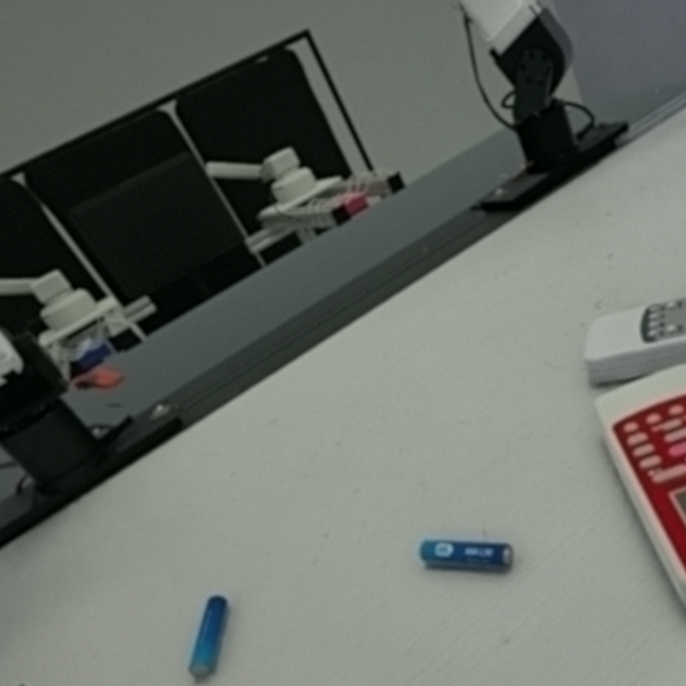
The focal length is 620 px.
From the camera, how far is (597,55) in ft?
3.282

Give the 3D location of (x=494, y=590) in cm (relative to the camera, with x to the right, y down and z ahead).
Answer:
(6.3, 10.3, 23.4)

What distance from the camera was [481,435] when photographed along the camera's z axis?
0.339 meters

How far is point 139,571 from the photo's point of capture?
401mm

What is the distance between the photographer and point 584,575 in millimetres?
216

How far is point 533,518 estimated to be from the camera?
0.258 meters

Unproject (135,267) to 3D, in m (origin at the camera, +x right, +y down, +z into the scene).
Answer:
(-0.560, -0.179, 2.004)

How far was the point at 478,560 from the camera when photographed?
0.244m

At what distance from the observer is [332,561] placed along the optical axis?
0.307m

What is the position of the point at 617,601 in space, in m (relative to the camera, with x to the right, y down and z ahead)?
(0.099, 0.095, 0.198)

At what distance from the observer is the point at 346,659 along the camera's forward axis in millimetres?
243

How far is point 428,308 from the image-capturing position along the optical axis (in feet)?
1.847
